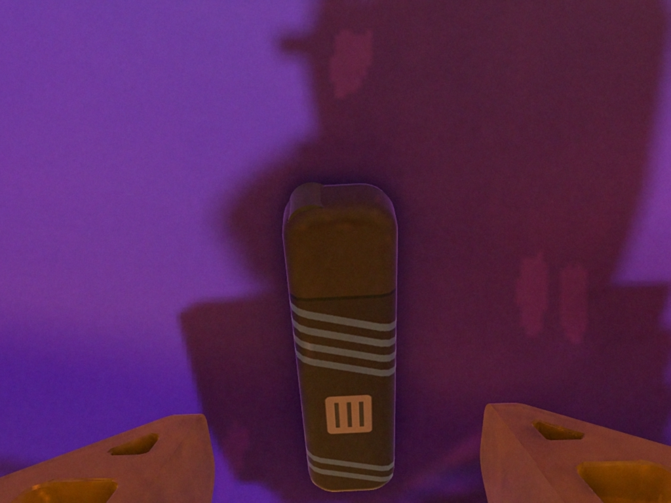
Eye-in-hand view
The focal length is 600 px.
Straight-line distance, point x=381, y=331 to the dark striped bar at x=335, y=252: 2 centimeters.
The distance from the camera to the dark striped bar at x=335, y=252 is 11 centimeters.
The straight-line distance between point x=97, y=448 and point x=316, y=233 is 5 centimeters.
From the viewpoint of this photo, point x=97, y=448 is 8 centimeters away.
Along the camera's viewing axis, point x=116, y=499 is 7 centimeters out.
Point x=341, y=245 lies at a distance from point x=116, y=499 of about 6 centimeters.
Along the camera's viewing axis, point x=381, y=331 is 12 centimeters out.
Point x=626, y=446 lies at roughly 8 centimeters from the camera.
